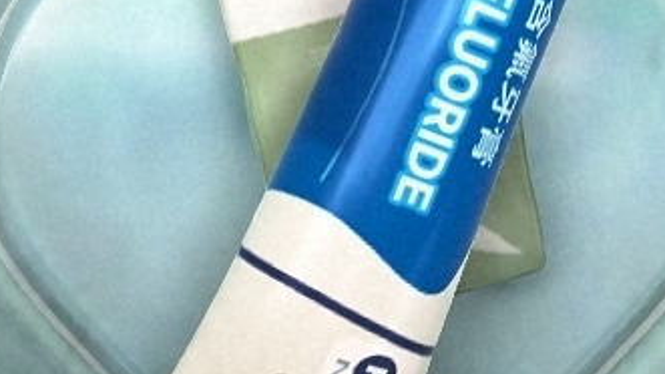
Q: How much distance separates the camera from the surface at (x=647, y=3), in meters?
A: 0.270 m
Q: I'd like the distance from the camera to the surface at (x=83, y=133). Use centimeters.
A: 25.9 cm
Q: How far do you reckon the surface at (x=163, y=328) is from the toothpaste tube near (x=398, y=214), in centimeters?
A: 7.5 cm
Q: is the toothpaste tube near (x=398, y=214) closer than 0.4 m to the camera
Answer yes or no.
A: Yes
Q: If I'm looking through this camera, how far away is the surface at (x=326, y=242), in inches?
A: 8.3 in
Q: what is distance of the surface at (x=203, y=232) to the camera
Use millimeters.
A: 262 mm
